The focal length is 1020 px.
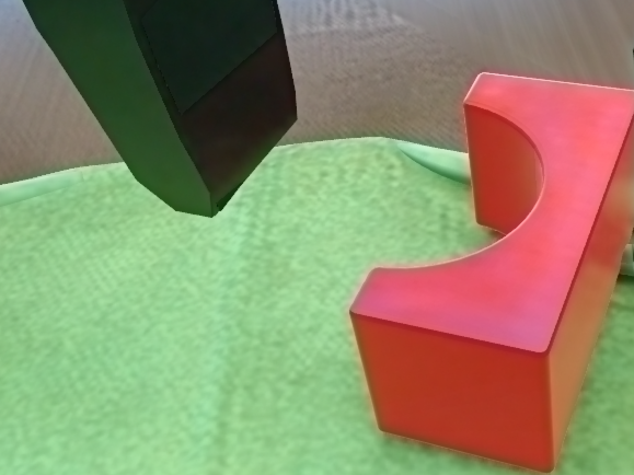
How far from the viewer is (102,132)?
0.797ft

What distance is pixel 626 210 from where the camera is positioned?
17.0cm

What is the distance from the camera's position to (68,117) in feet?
0.82

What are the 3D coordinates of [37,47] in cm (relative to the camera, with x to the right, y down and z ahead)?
(-7.4, -5.1, 28.0)

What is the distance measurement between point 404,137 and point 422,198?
0.083 ft

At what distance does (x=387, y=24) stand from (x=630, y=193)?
0.356 ft

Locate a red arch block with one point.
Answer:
[537,175]

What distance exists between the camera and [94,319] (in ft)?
0.63

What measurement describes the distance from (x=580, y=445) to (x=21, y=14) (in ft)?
0.69

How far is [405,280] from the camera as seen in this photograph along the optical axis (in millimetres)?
143

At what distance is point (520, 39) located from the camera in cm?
24.6

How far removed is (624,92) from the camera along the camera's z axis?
6.48 inches

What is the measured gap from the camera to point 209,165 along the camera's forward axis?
0.13 metres

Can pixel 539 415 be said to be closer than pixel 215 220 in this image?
Yes

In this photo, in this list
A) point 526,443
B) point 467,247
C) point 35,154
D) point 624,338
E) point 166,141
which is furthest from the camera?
point 35,154

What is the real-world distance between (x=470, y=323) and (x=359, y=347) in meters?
0.02

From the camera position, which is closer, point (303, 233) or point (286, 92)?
point (286, 92)

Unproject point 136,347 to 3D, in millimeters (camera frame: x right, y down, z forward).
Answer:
(-32, 20, 184)
